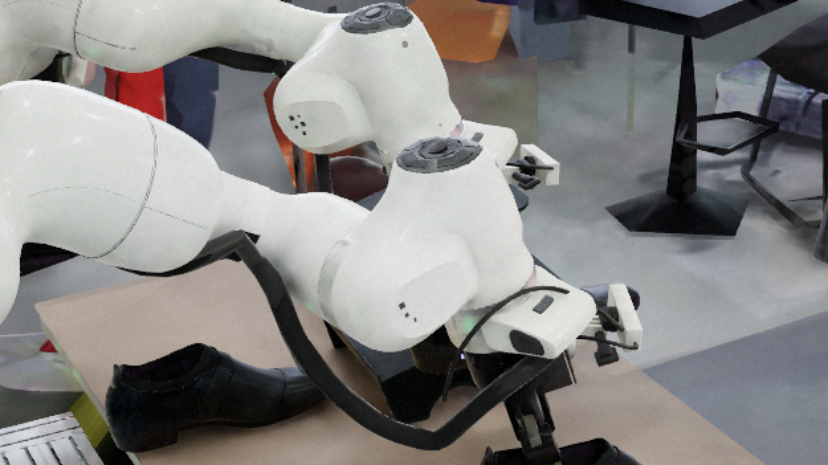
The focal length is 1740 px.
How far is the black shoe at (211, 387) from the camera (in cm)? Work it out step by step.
Real size ≈ 10.0 cm
Opposite edges: (202, 343), (220, 425)
Size in the image = √((220 - 202)² + (425 - 343)²) = 84 px
Distance from the camera = focal length × real size / size in the image = 1740 × 10.0 / 84 = 207.1 cm
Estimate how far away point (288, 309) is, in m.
1.43
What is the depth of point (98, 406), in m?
2.11
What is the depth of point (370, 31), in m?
1.66
